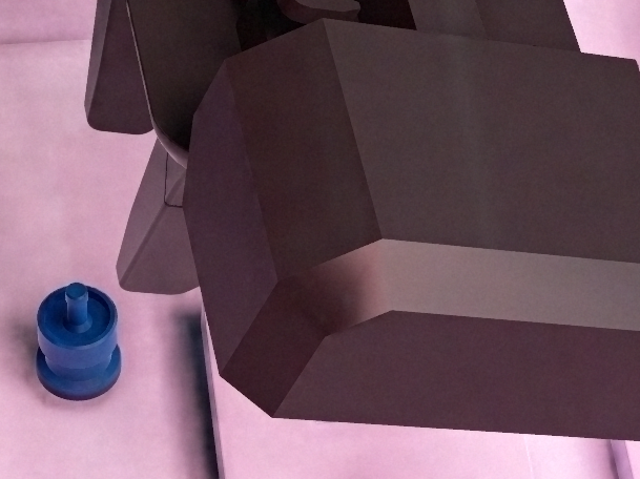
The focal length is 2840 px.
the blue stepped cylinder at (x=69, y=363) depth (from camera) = 46 cm
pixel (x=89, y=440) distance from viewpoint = 47 cm
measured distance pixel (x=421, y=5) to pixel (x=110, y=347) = 13 cm
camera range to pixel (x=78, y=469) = 46 cm
